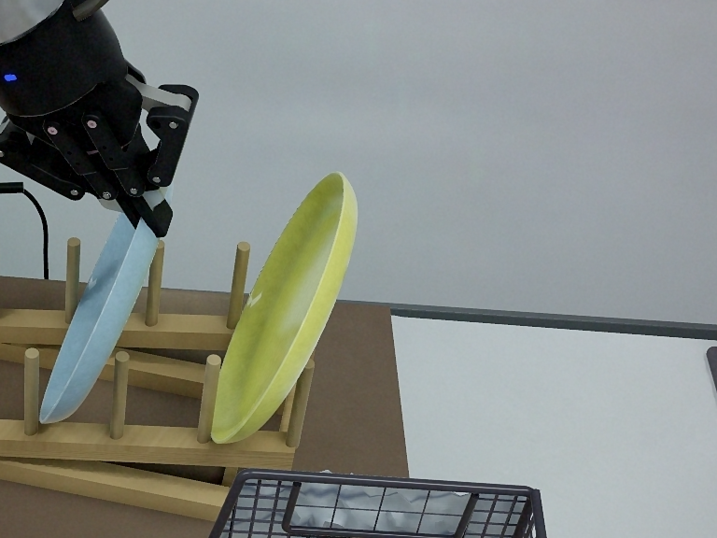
Query: At what distance from the camera does the yellow plate at (319, 252) appear?
A. 398 millimetres
B. 1013 millimetres
C. 1615 millimetres
D. 635 millimetres
Result: B
Query: Work out how far the light blue plate at (119, 290) is from the camera's viewpoint.
A. 602 millimetres
B. 1404 millimetres
C. 919 millimetres
Result: C
Query: distance from camera to point (689, 332)?
A. 9676 millimetres
B. 4646 millimetres
C. 2231 millimetres
D. 1071 millimetres
Result: C
Query: Give the 3D distance separating the light blue plate at (119, 290) and the yellow plate at (319, 252).
A. 327 millimetres
B. 485 millimetres
C. 221 millimetres
D. 149 millimetres
Result: D
